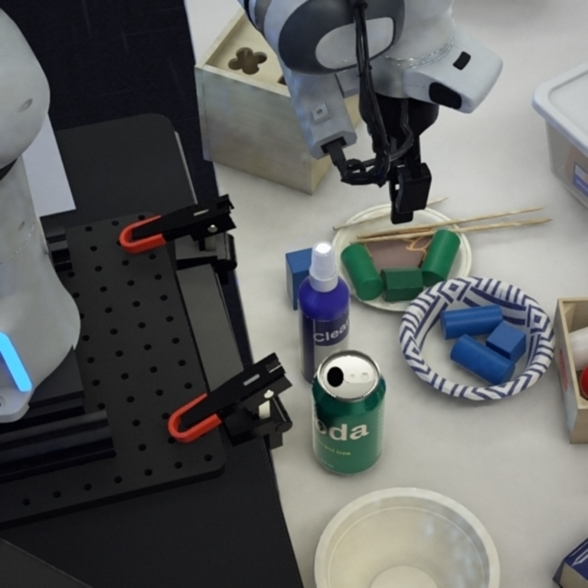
From where the picture was taken, the wooden box at (250, 133) is about 1.54m away.
The range from the camera to the wooden skewer at (527, 222) is 1.52m.
In terms of distance to the camera, between the green soda can at (355, 406) and the green cylindrical block at (361, 272) the larger belongs to the green cylindrical block.
Measured from the camera, the blue spray bottle at (324, 296) is 1.31m away.
The green soda can at (355, 406) and the wooden box at (250, 133) sit about 0.40m from each other.
From the viewpoint of this photo, the spot at pixel (51, 80) is 2.78m away.
The direct distance between the blue spray bottle at (324, 296) and the spot at pixel (151, 276) works out to 0.16m.
